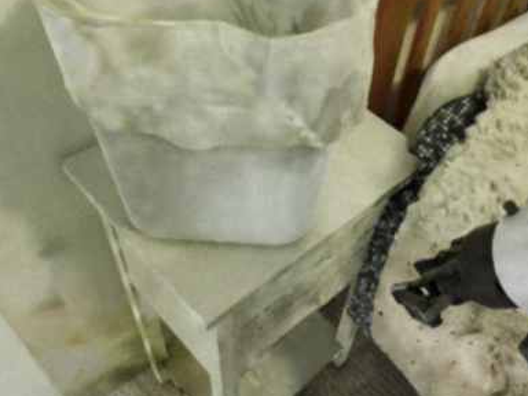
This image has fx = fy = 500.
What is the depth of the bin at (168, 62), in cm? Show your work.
Physical size ≈ 24.6 cm
Edge pixels: (58, 62), (368, 93)
Apparent size = √((368 − 58)² + (93 − 62)²) = 312 px
Distance from the camera = focal length × physical size / apparent size = 500 × 24.6 / 312 = 39.4 cm
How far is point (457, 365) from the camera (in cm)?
70.0
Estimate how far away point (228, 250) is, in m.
0.570
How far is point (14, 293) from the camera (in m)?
0.739
